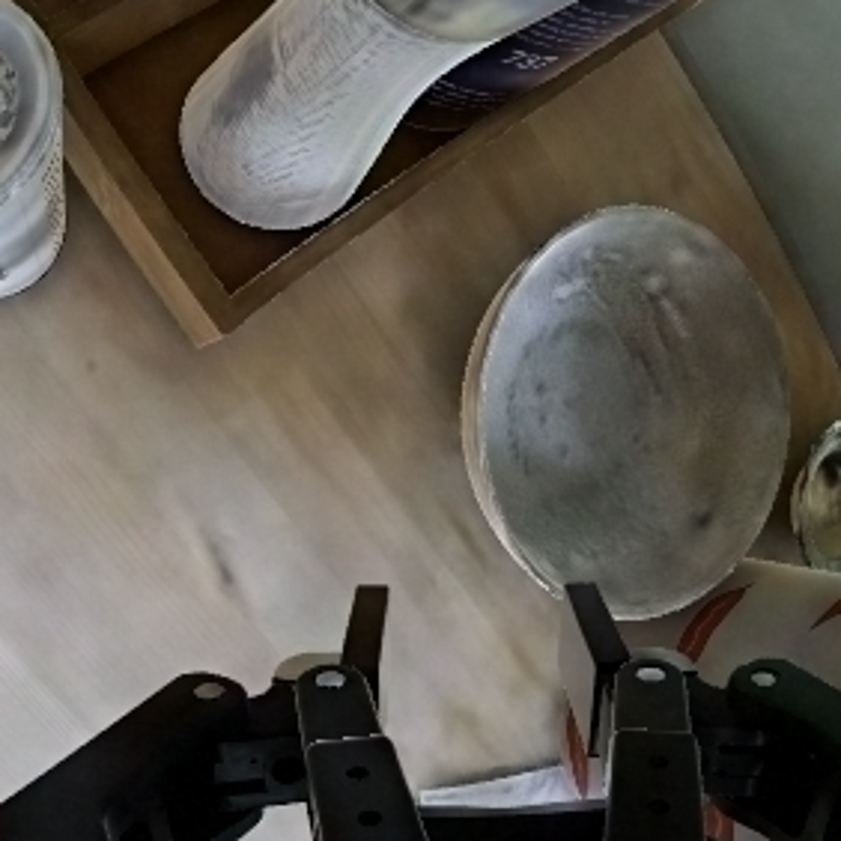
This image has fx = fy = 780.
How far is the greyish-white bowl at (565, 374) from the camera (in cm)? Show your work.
True size ≈ 14.3 cm
Opposite edges: (626, 206), (626, 619)
Size in the image = 619 - 206 = 413 px
Depth = focal length × true size / size in the image = 780 × 14.3 / 413 = 27.0 cm
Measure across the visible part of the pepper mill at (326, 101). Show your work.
True size ≈ 4.8 cm
Opposite edges: (244, 31), (381, 148)
Size in the image = √((381 - 244)² + (148 - 31)²) = 180 px
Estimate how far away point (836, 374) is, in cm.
37.9
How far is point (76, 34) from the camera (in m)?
0.19
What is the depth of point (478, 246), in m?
0.29
